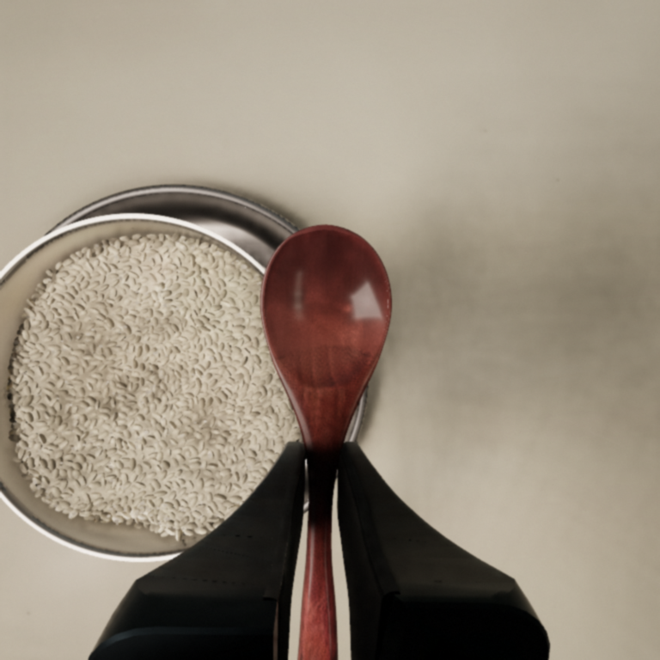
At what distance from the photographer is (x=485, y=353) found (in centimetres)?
21.1

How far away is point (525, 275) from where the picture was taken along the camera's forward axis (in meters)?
0.21

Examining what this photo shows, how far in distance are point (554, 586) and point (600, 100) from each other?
28.7 cm

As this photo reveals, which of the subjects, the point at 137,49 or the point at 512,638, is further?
the point at 137,49

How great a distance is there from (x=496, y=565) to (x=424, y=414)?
104mm

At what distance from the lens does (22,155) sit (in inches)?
7.76

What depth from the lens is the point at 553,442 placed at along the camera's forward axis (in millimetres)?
215

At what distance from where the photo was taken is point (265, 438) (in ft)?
0.49

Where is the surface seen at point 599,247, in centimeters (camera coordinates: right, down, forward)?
(15.6, -4.8, 20.9)

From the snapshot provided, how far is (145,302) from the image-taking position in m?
0.15

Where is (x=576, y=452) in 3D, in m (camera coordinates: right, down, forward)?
(0.147, 0.073, 0.216)

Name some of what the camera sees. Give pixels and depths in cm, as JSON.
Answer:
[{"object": "reddish brown wooden spoon", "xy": [309, 307], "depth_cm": 11.6}]

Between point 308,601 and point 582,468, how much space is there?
0.623 ft

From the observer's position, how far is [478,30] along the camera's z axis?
200 millimetres

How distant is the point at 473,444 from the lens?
21.4cm

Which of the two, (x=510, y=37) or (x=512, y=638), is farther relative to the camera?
(x=510, y=37)

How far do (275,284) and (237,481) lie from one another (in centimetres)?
9.0

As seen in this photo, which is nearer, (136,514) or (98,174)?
(136,514)
